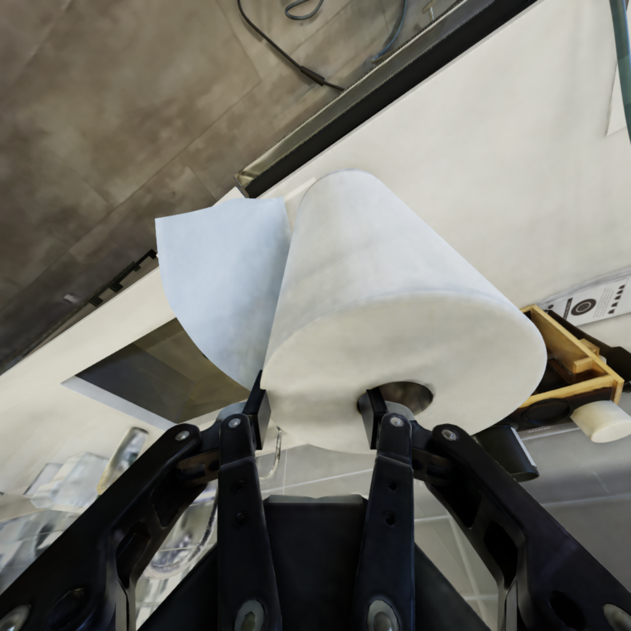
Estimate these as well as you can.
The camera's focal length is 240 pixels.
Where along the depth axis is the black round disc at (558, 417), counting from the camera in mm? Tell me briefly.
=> 422 mm or so.
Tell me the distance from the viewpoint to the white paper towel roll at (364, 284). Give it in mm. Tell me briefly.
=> Roughly 93 mm.
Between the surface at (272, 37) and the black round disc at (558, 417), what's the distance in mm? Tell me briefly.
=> 1363 mm
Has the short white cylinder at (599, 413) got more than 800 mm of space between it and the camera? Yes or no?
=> No.
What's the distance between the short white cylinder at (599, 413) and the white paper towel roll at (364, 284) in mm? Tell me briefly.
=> Looks like 559 mm.
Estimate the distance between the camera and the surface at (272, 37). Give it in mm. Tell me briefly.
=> I'd say 827 mm.
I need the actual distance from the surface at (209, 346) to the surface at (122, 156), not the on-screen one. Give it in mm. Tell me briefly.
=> My estimate is 1385 mm.
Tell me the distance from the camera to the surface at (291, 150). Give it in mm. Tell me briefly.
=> 366 mm or so.
